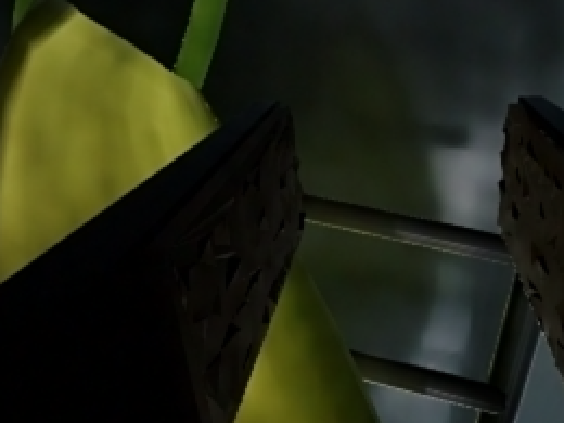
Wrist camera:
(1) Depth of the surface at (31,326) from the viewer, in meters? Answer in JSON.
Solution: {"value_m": 0.032}
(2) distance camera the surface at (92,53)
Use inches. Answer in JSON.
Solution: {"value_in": 5.9}
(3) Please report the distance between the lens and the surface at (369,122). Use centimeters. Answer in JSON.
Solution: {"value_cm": 34.6}
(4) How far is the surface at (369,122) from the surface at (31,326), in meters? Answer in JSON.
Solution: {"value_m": 0.336}
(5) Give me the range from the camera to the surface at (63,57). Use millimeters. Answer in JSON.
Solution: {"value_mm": 142}
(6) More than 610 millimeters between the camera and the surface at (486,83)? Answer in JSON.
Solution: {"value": false}
